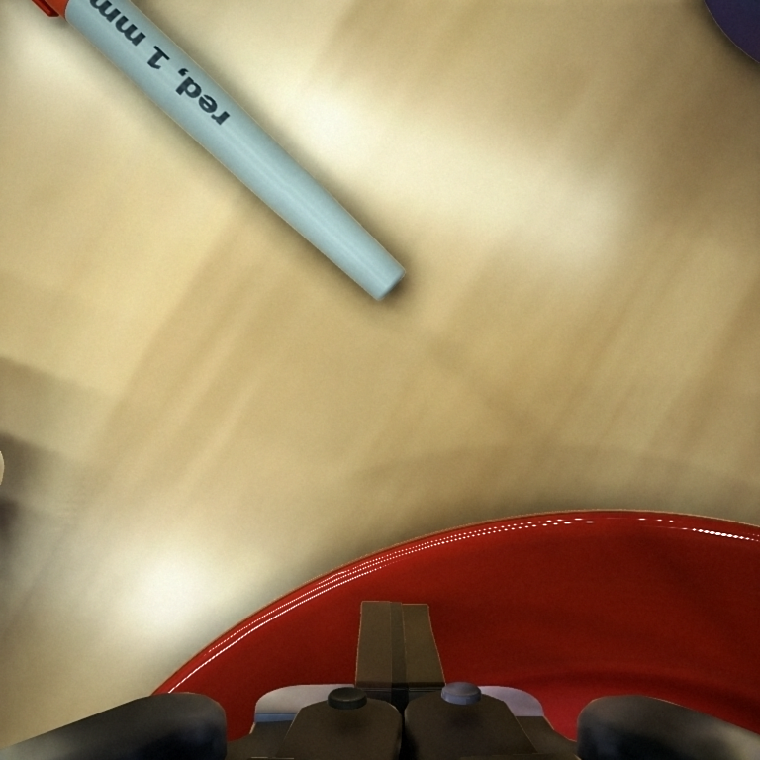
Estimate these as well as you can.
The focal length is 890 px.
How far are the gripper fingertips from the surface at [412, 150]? Estimated at 0.108 m.
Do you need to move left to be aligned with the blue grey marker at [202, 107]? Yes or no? Yes
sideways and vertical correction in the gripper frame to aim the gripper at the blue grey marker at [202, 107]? In gripper coordinates, pointing the fingers straight at the blue grey marker at [202, 107] calls for a shift of 0.039 m to the left and 0.100 m up.
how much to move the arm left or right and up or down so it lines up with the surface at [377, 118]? I'd say 0.003 m to the left and 0.101 m up.
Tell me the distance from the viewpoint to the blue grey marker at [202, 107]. The blue grey marker at [202, 107] sits about 0.180 m away.
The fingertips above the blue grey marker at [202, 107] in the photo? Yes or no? No.
